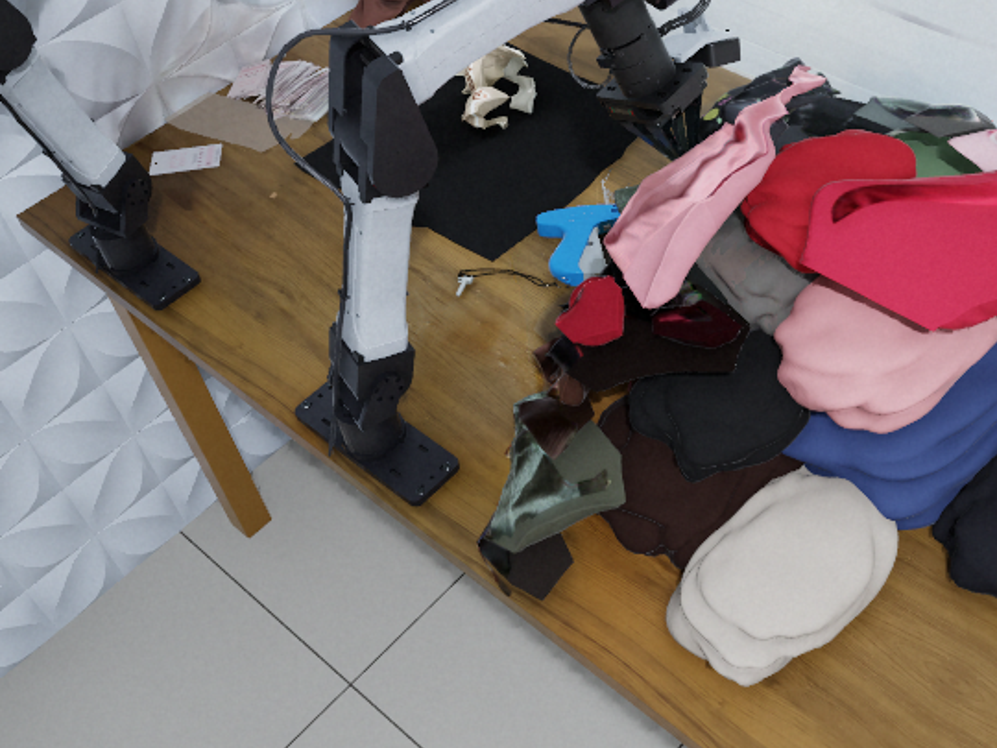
Can I get the width of the beige garment located at (x=846, y=553)? Round it. Answer in a sentence.
In reality, the beige garment located at (x=846, y=553) is 14cm wide.
closest to cam between the beige garment located at (x=846, y=553) and the flat beige scrap located at (x=207, y=108)? Answer in a sentence.
Looking at the beige garment located at (x=846, y=553) and the flat beige scrap located at (x=207, y=108), what sits nearer the lens is the beige garment.
Depth to the pink garment located at (x=652, y=222), please. Round it. Answer in a sentence.
In camera coordinates, the pink garment located at (x=652, y=222) has a depth of 116cm.
What's the span of the beige garment located at (x=846, y=553) along its longest direction? Round it. Answer in a sentence.
The actual length of the beige garment located at (x=846, y=553) is close to 22cm.
